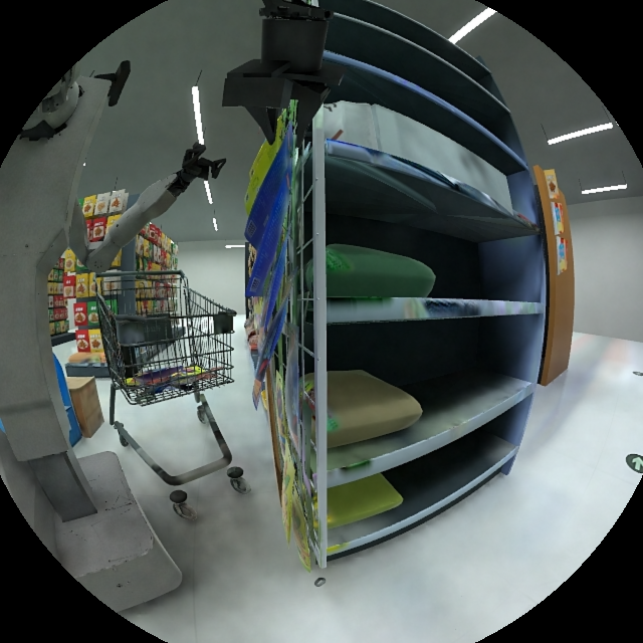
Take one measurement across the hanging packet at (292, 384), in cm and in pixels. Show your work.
Real size ≈ 16.9 cm
Opposite edges: (291, 322), (293, 443)
Size in pixels = sqrt((293 - 291)^2 + (443 - 322)^2) = 121 px
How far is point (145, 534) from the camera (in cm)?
29.7
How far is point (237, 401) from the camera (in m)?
1.668
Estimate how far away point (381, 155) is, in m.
0.340
